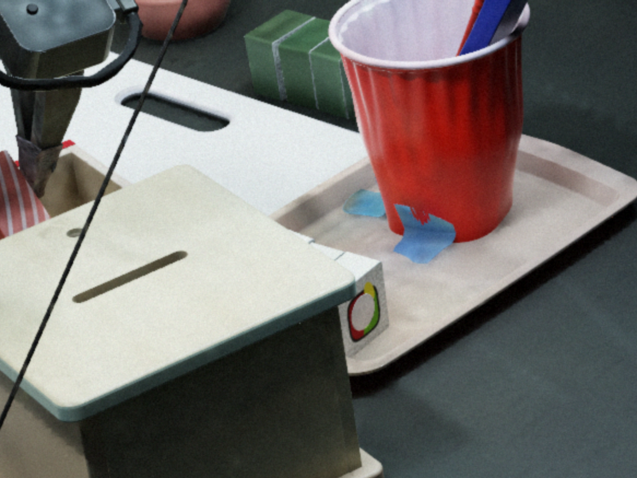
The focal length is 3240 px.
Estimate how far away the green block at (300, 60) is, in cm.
184.0
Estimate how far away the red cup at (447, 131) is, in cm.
163.0
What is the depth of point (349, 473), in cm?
147.4
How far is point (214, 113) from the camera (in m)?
1.806
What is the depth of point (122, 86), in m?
1.842
